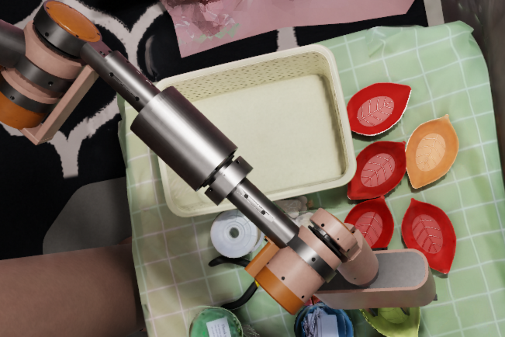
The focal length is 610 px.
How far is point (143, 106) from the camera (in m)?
0.581
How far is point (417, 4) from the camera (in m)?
1.320
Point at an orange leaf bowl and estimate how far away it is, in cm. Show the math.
Location: (427, 140)
Edges: (406, 161), (458, 140)
Apparent size = sqrt((458 - 406)**2 + (161 - 140)**2) = 56 px
Real size ~ 8.0 cm
Distance from the camera = focal length * real size / apparent size = 610 * 8.0 / 56 = 87.1 cm
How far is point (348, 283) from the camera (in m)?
0.707
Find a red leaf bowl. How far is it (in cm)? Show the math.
Location: (383, 112)
Edges: (378, 82), (378, 133)
Apparent size = 133 - 82 = 51 px
Real size ~ 7.6 cm
Distance from the camera = focal length * real size / apparent size = 610 * 7.6 / 51 = 90.9 cm
